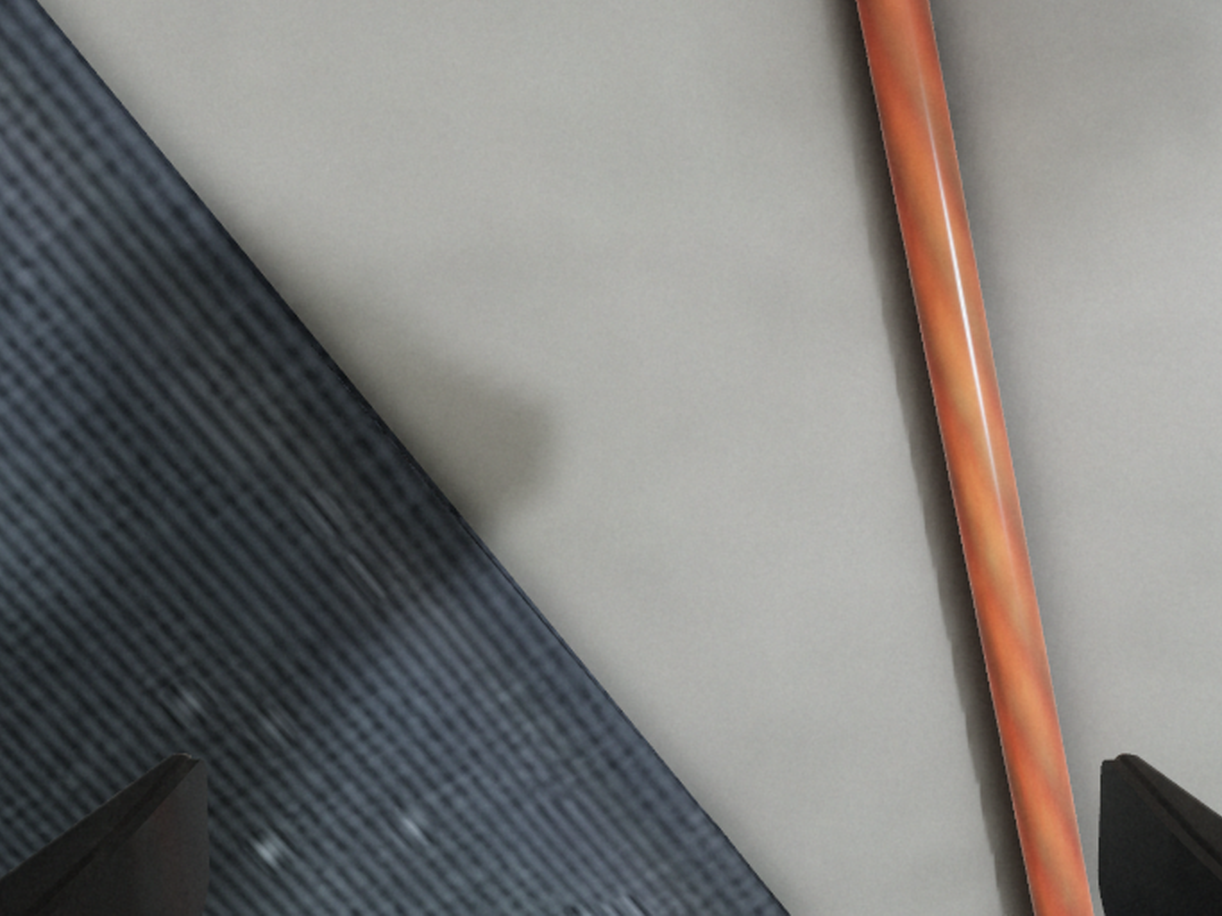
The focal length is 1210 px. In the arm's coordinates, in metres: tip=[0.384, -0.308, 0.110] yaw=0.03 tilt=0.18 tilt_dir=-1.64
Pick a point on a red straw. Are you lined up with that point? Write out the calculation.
Red straw: at (945, 337)
Spot straight below the gripper: (661, 511)
Gap right in the picture ~ 0.036 m
Gap up in the picture ~ 0.027 m
Picture right, in the arm's axes = (cos(yaw), sin(yaw)) = (cos(0.03), sin(0.03)) = (1.000, 0.030)
Picture up, in the arm's axes = (-sin(yaw), cos(yaw)) = (-0.030, 1.000)
Move = gap right * picture right + gap up * picture up = 0.036 * (1.000, 0.030) + 0.027 * (-0.030, 1.000) = (0.035, 0.028) m
Goal = tip + move = (0.384, -0.308) + (0.035, 0.028) = (0.419, -0.280) m
Length of the move = sqrt(0.035**2 + 0.028**2) = 0.045 m
Lined up (within 0.02 m)? 0.045 >= 0.02, so no
